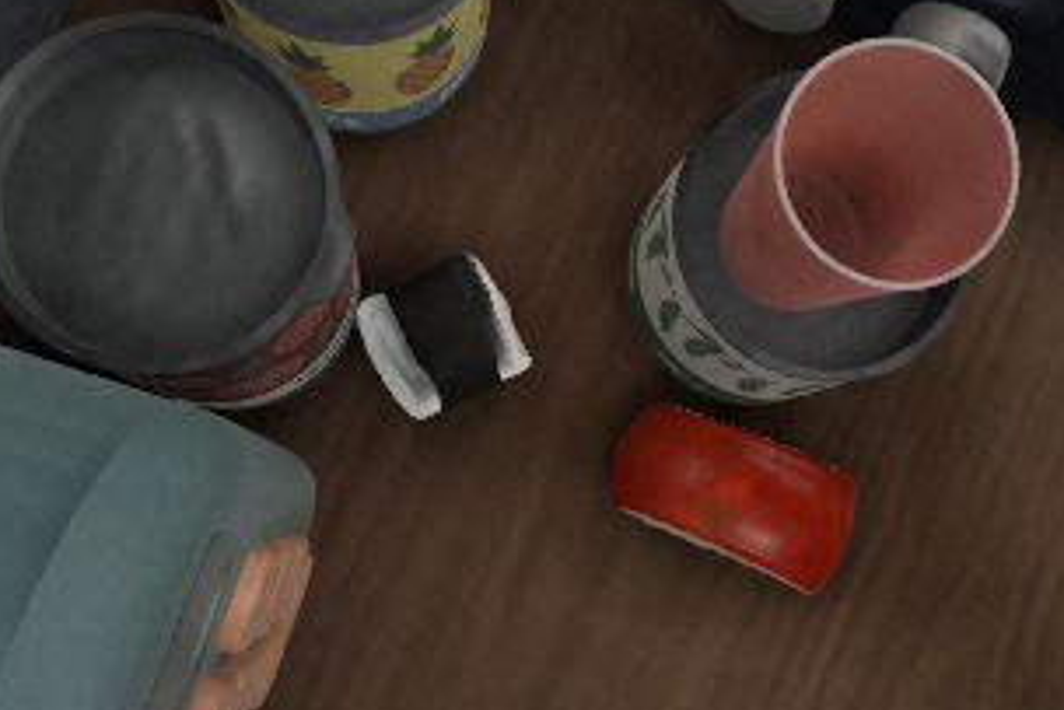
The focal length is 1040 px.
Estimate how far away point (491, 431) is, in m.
0.26
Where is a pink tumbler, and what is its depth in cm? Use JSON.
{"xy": [820, 194], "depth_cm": 22.3}
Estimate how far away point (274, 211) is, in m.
0.19
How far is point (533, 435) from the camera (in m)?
0.26
